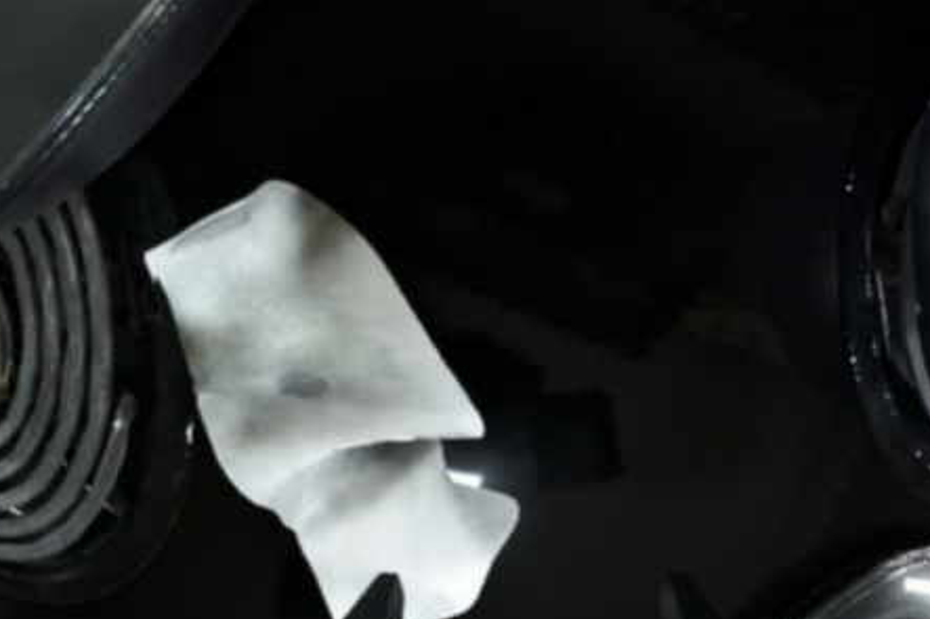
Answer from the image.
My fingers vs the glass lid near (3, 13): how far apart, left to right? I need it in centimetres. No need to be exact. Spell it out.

left by twelve centimetres

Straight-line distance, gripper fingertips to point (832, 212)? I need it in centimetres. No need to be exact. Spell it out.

seventeen centimetres

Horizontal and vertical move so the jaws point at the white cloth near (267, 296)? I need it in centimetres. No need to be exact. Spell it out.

left by eight centimetres, up by four centimetres

